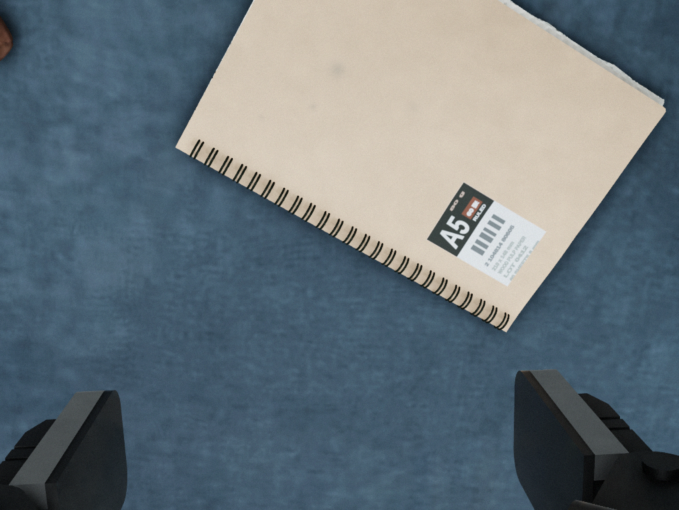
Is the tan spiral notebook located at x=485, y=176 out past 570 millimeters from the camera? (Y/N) N
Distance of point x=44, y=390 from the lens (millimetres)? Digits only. 460
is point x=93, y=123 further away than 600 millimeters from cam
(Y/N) N
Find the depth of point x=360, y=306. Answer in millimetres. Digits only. 458
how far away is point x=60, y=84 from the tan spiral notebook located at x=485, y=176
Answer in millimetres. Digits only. 229
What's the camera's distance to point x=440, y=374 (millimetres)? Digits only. 473
